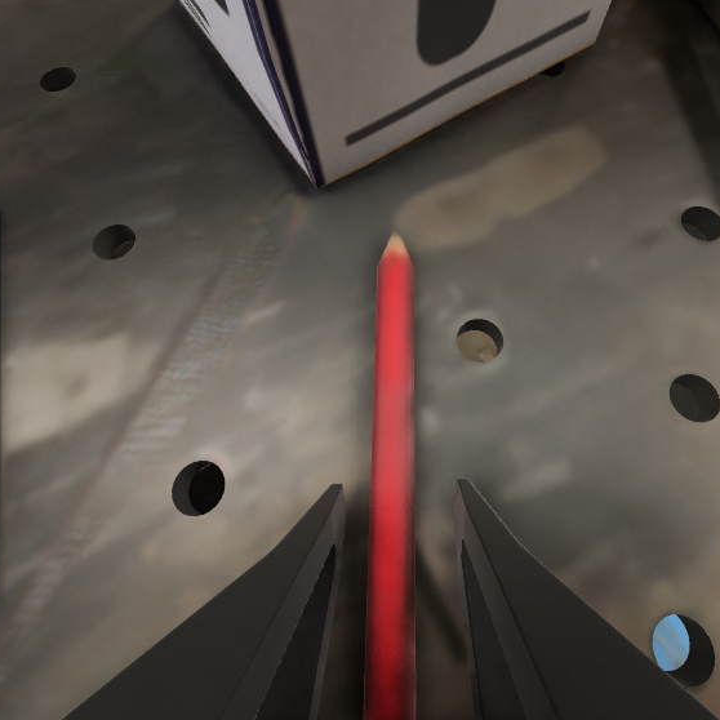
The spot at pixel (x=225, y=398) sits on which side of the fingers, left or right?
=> left
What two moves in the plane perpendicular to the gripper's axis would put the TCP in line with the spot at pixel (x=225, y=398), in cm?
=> 5.7 left; 1.5 up
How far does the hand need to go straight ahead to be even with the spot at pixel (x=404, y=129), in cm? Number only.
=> 9.7
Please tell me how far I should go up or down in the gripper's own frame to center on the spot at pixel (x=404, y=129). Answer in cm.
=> 9.6 up
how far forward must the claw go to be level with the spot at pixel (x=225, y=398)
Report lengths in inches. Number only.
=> 1.1
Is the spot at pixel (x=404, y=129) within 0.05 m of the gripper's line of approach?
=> No
